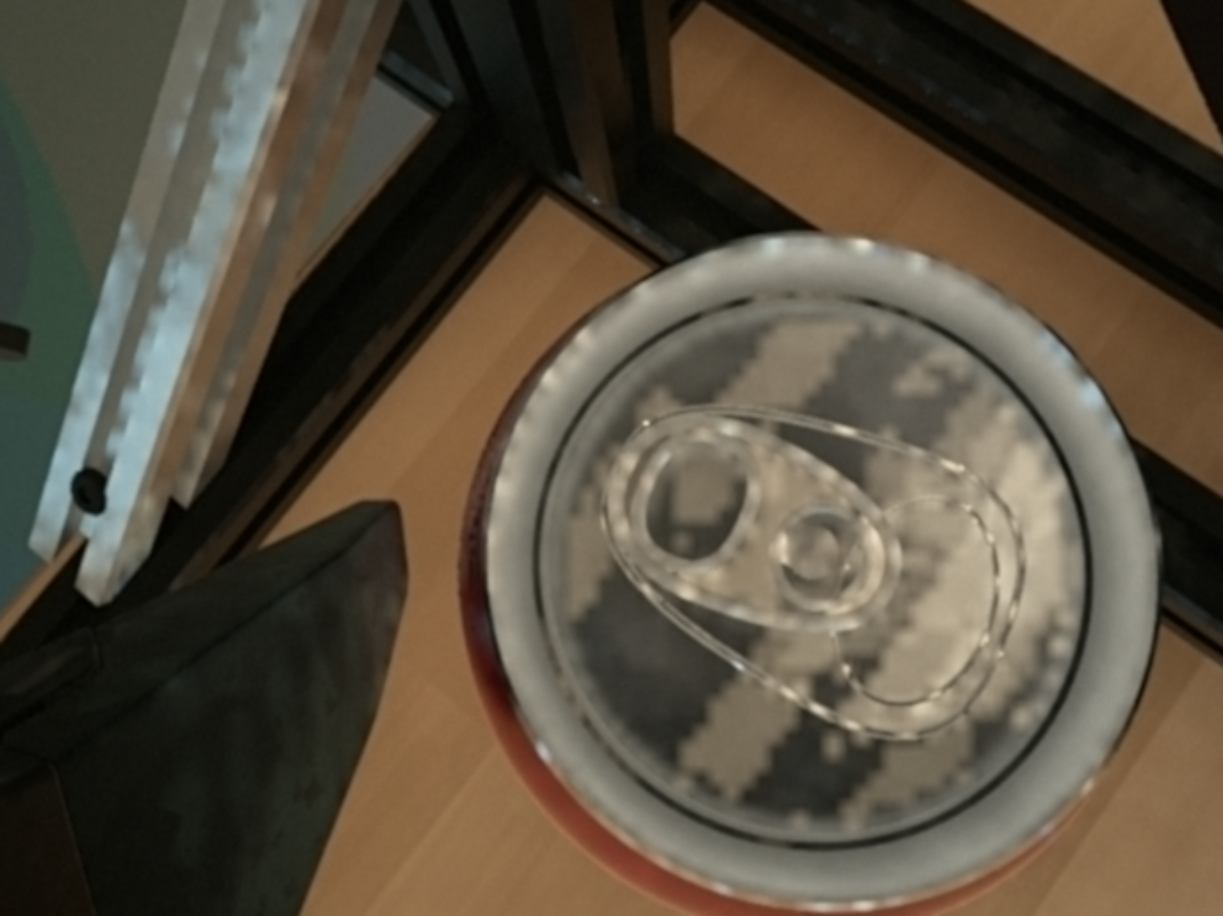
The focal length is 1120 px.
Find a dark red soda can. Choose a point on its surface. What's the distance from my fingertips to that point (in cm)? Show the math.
Where the fingertips would meet: at (813, 554), depth ≈ 10.8 cm
Dark red soda can: at (753, 492), depth ≈ 9.3 cm
Forward = object depth − fingertip depth = 9.3 − 10.8 = -1.5 cm
Right of the fingertips ≈ -0.8 cm
Down from the fingertips ≈ -0.7 cm
Distance = √(forward² + right² + down²) = √((-1.5)² + (-0.8)² + (-0.7)²) = 1.8 cm
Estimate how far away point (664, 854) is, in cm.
8.5
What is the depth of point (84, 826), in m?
0.061
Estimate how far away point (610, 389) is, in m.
0.100
